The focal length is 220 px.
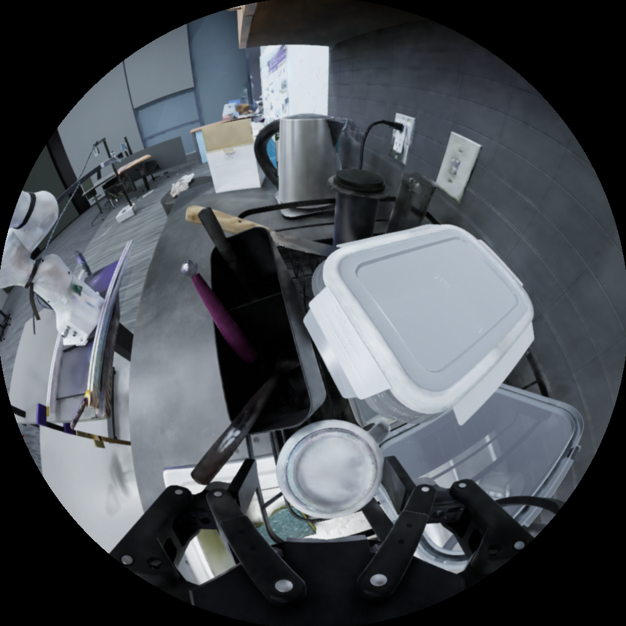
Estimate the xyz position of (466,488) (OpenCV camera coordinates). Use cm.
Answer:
(7.0, 8.1, 5.8)

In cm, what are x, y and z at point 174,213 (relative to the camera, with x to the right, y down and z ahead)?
(-44.3, -31.8, 54.8)

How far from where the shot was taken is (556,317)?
155mm

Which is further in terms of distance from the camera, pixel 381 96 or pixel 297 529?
pixel 381 96

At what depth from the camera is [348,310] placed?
0.410 ft

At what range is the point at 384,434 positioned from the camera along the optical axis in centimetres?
13.5

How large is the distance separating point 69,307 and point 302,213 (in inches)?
25.65

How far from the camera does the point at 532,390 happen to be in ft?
0.65

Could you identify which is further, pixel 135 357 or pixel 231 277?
pixel 135 357

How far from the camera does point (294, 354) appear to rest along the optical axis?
0.21 m

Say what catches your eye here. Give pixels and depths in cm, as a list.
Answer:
- silver electric kettle [302,153]: 36.6 cm
- dark utensil [244,425]: 11.3 cm
- purple utensil [235,334]: 14.5 cm
- cup [348,478]: 10.8 cm

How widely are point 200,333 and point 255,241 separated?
0.21m

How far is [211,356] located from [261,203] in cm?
43.7

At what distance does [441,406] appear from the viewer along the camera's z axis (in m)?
0.09

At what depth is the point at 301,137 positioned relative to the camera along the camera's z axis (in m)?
0.34

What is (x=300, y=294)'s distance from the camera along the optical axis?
342 mm

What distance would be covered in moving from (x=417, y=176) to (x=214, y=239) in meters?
0.29

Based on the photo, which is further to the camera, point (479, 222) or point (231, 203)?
point (231, 203)
